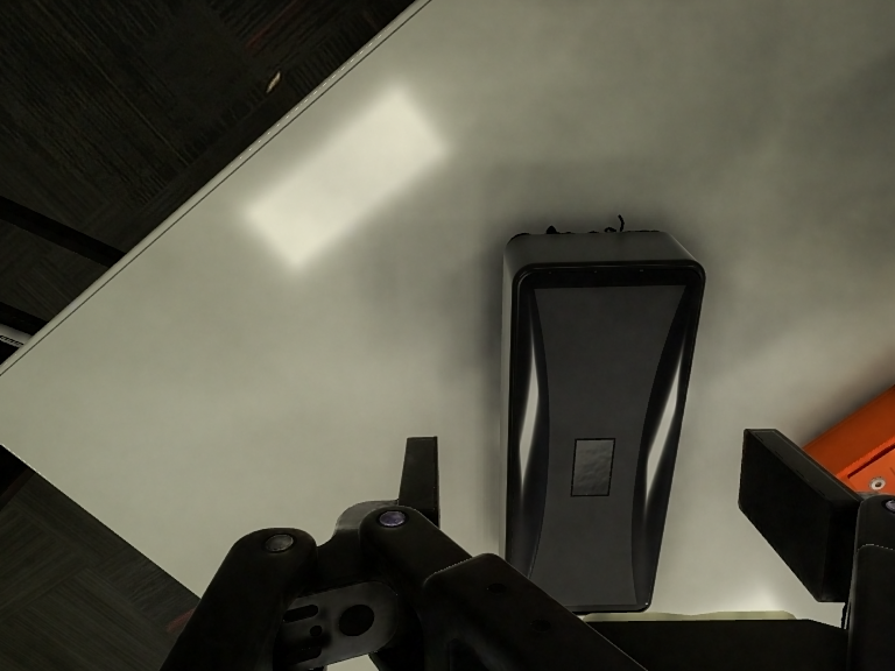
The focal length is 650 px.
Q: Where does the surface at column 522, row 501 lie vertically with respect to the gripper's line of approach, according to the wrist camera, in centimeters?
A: About 2.3 cm down.
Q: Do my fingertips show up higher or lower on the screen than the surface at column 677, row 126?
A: The fingertips are lower in the image.
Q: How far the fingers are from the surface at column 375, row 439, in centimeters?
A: It's 7.5 cm.
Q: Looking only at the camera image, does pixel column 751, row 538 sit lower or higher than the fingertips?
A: In the camera image, pixel column 751, row 538 appears lower than the fingertips.
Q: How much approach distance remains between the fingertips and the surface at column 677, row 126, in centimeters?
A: It's 2.4 cm.
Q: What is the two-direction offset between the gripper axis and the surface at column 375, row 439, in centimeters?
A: The gripper should go 5.8 cm to the left and 1.6 cm down.
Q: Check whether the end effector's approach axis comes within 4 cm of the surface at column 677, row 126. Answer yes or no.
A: No
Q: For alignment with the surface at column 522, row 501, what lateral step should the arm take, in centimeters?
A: Probably 1.3 cm to the left.
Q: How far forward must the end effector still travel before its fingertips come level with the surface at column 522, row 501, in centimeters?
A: 1.6 cm ahead.
